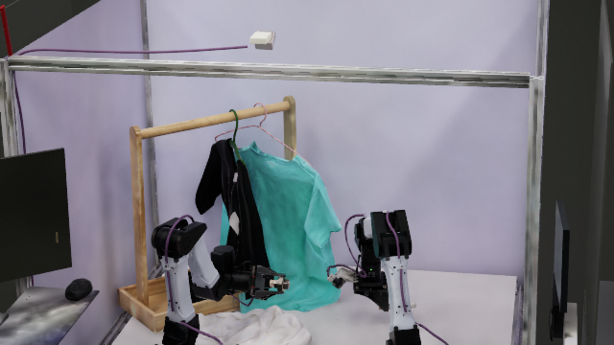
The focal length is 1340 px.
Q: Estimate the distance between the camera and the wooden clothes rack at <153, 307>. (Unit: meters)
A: I'd estimate 4.00 metres.
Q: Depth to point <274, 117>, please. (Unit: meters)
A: Roughly 4.17 metres.
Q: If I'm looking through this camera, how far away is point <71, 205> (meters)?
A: The depth is 3.62 metres.
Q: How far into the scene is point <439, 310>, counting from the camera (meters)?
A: Roughly 3.96 metres.
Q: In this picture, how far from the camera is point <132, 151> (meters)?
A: I'd say 3.78 metres.
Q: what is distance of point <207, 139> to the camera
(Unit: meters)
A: 4.24 metres, roughly.
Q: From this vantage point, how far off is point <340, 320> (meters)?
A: Close to 3.91 metres.
